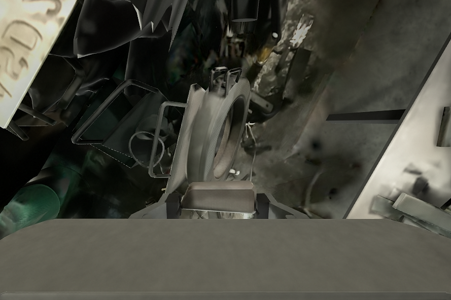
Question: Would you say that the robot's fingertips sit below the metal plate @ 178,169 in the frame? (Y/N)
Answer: Y.

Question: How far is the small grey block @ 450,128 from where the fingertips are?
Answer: 39.8 centimeters away.

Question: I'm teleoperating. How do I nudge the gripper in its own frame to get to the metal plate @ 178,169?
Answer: The hand-frame displacement from the fingertips to the metal plate @ 178,169 is 10.1 centimeters to the left, 8.5 centimeters down and 33.1 centimeters forward.

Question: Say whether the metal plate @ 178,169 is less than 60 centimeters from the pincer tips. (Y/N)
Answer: Y

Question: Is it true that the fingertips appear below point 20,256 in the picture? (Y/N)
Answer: N.

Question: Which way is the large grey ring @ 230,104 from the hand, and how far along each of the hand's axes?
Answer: 6.0 centimeters to the right, 10.9 centimeters up and 42.8 centimeters forward to reach the large grey ring.

